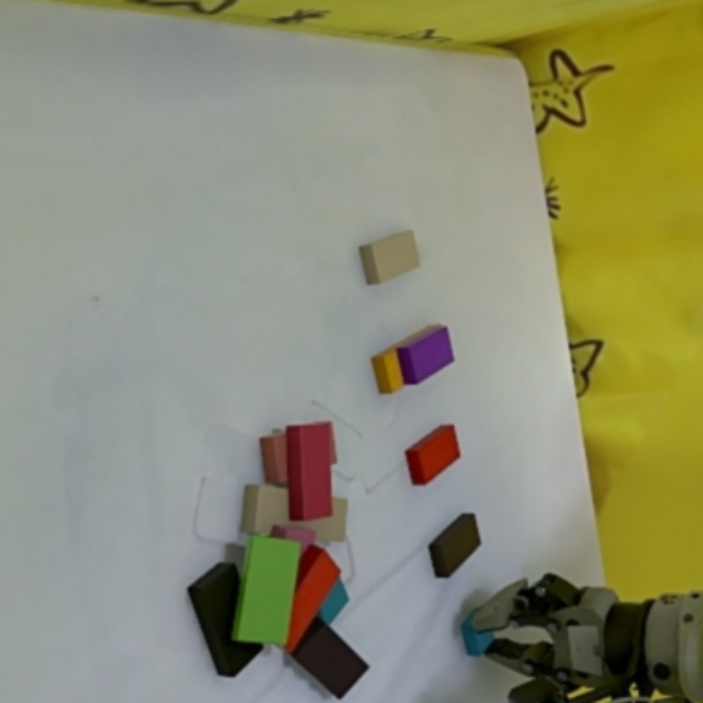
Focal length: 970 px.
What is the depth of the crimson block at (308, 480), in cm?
60.2
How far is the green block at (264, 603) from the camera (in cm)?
54.5
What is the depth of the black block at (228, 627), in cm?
57.8
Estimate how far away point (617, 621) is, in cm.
72.8
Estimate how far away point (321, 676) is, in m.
0.622
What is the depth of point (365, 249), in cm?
70.0
